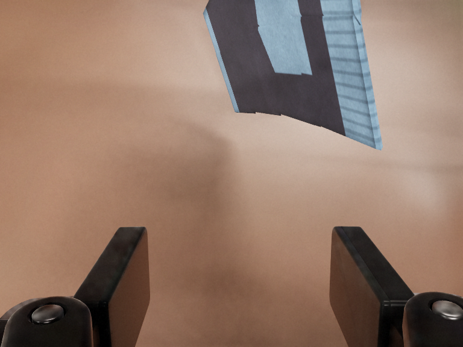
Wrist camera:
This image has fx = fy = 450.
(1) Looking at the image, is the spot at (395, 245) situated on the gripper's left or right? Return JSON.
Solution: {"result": "right"}
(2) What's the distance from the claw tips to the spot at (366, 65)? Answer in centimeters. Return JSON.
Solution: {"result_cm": 14.0}
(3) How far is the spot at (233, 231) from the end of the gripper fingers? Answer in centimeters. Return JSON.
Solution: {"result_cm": 38.0}
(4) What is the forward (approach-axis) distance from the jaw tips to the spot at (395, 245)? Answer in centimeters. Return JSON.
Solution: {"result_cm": 34.5}
